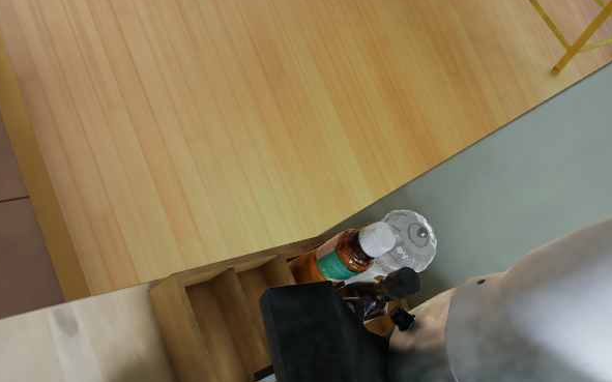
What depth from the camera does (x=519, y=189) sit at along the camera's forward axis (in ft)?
2.85

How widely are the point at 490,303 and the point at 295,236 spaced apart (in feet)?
5.84

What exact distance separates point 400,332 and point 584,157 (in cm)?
38.8

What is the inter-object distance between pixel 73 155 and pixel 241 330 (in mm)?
1171

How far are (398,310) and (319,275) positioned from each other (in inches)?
16.48

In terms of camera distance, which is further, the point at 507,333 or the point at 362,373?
the point at 362,373

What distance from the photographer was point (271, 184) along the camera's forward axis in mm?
2238

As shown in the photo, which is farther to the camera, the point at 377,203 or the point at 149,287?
the point at 377,203

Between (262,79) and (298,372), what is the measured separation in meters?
1.94

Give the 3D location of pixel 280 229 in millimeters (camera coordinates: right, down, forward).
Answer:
(-62, 91, 2199)

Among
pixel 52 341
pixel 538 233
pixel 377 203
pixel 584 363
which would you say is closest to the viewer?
pixel 584 363

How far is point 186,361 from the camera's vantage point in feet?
2.73

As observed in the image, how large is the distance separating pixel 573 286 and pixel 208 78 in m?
1.91

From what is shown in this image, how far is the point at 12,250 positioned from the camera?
5.846 feet

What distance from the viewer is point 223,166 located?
2173 millimetres

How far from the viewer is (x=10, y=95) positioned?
1912mm

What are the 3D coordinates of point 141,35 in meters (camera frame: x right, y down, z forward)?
(-0.389, -0.367, 2.182)

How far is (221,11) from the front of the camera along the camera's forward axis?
2366 mm

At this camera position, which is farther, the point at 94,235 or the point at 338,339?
the point at 94,235

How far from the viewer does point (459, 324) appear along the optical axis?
0.45m

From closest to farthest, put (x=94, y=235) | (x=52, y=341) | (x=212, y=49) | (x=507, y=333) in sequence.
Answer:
(x=507, y=333) → (x=52, y=341) → (x=94, y=235) → (x=212, y=49)

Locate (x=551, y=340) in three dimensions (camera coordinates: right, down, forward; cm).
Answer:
(10.5, 6.4, 40.5)

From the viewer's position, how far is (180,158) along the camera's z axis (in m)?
2.11
